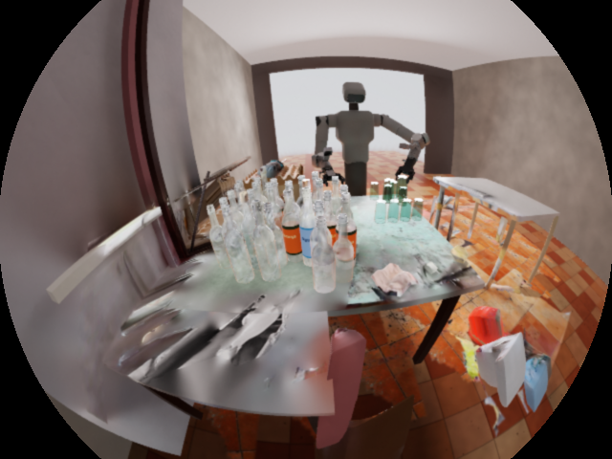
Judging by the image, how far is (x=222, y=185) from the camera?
1.124 meters

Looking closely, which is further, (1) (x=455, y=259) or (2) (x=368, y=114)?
(2) (x=368, y=114)

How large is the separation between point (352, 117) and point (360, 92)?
0.182m

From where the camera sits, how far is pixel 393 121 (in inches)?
49.33

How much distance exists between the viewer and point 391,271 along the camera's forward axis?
2.270 ft

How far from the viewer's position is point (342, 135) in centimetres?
131.1

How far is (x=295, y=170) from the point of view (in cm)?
118.3

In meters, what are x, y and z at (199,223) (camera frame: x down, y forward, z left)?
(-0.038, 1.177, 0.647)

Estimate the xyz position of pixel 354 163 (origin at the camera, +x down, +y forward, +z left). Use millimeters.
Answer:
(-468, 1417, -340)

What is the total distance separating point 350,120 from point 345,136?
4.40 inches

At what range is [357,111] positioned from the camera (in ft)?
4.081

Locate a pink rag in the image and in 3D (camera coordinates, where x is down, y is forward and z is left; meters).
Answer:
(384,277), at (0.163, 0.670, -0.266)

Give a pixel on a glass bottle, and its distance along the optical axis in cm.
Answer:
[319, 261], 58.9 cm

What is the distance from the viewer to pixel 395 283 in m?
0.636

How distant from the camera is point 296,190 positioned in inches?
42.40

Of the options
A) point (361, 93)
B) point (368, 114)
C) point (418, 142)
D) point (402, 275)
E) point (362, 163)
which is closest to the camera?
point (402, 275)

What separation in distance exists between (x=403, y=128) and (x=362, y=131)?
285mm

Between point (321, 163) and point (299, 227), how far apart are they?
20.43 inches

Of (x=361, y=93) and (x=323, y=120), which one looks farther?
(x=323, y=120)
